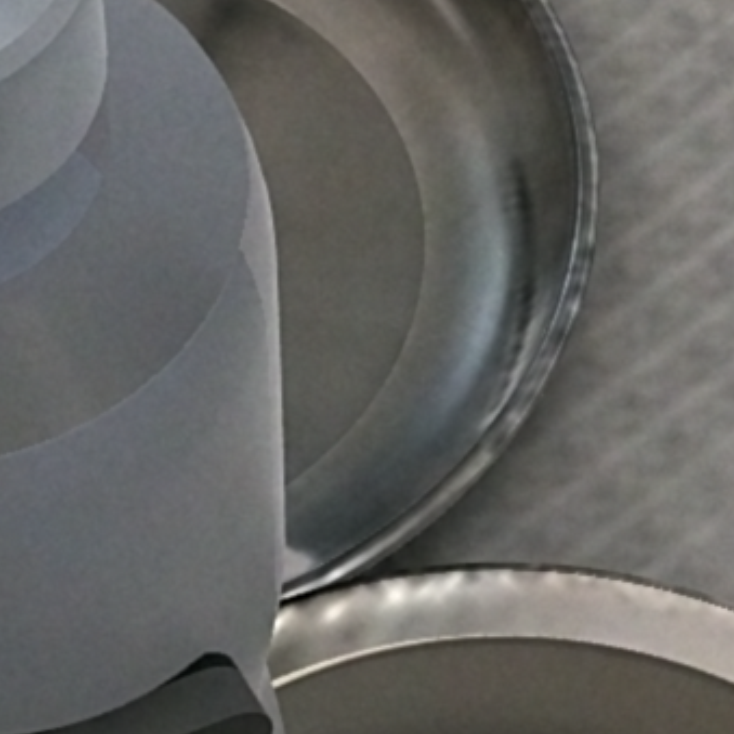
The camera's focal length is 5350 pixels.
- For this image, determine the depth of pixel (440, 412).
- 67.6 cm
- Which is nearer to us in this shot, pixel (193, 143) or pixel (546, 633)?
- pixel (193, 143)
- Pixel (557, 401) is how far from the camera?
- 68.1 cm
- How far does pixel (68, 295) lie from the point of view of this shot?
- 40.6 cm
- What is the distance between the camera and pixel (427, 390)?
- 67.9 cm
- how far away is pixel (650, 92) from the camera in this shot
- 70.7 cm
